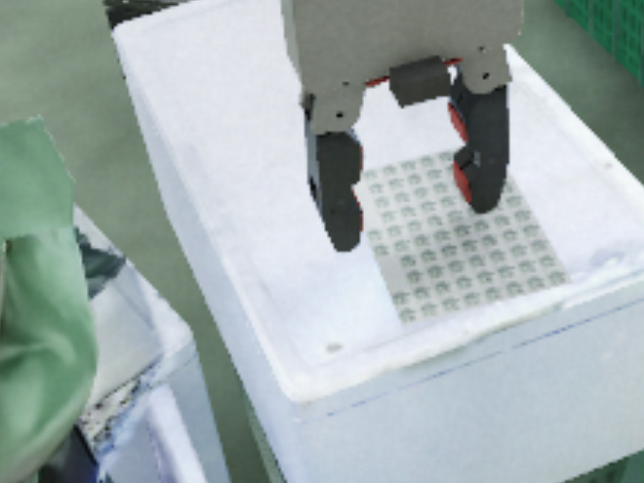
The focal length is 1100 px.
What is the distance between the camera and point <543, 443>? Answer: 1.119 m
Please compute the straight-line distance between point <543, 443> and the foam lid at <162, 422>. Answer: 0.373 m
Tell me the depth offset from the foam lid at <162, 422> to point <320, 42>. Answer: -0.243 m
